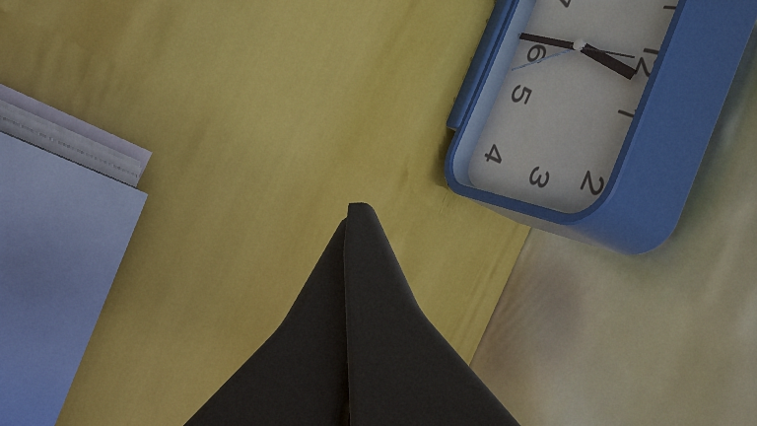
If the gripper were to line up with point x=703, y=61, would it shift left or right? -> right
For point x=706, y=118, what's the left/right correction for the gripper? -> 12.6 cm to the right
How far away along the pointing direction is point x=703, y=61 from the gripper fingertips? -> 16.8 cm
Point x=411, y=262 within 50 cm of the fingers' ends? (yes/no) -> yes
